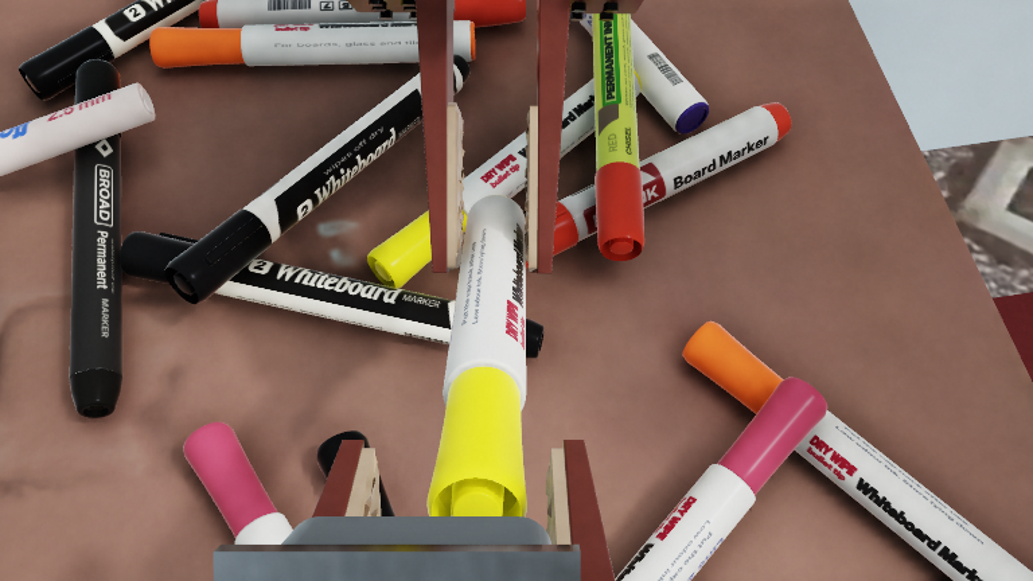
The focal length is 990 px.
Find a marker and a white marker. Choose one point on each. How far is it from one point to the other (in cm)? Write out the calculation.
Marker: pixel (866, 467), depth ≈ 29.8 cm
White marker: pixel (701, 517), depth ≈ 28.1 cm
Difference across the image ≈ 5.4 cm
Depth difference = 29.8 - 28.1 = 1.7 cm
Distance = √(difference across the image² + depth difference²) = √(5.4² + 1.7²) = 5.7 cm
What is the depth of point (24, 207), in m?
0.373
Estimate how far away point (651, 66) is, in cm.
38.7
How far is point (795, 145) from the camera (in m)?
0.386
